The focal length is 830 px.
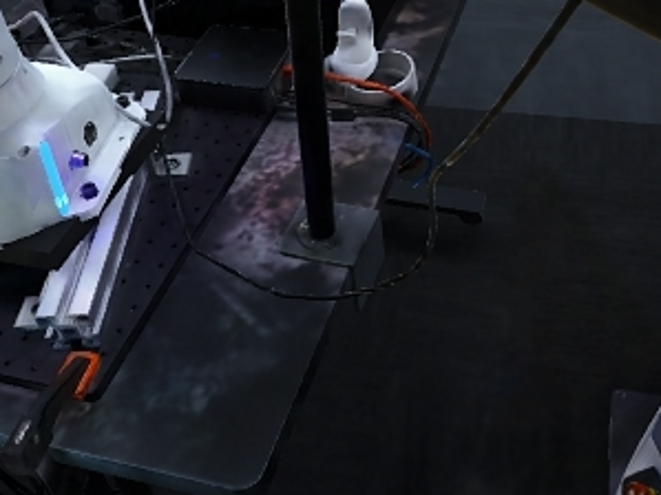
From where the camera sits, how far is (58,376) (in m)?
0.72

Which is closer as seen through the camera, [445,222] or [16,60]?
[16,60]

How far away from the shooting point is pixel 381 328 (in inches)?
66.41

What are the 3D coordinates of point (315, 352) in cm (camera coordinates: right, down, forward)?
(-1.1, 8.9, 74.5)

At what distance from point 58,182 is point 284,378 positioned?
25.9 centimetres

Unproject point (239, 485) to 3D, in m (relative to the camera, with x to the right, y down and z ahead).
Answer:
(-0.065, 0.177, 0.671)

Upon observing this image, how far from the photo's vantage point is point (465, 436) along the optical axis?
4.958ft

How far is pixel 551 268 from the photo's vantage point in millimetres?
1744

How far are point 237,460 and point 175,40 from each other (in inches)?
23.63

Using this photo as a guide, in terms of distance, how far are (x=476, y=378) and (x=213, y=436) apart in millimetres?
962

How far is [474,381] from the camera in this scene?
1.58 m

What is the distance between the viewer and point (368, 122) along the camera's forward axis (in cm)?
94.8

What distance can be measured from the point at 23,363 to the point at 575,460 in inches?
39.95

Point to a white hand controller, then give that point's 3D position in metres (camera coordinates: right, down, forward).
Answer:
[352, 29], at (0.025, -0.244, 0.914)

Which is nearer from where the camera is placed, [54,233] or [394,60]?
[54,233]

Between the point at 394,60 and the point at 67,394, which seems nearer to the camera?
the point at 67,394

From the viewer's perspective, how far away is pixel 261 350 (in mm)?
753

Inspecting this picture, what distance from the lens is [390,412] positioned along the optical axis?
1560 mm
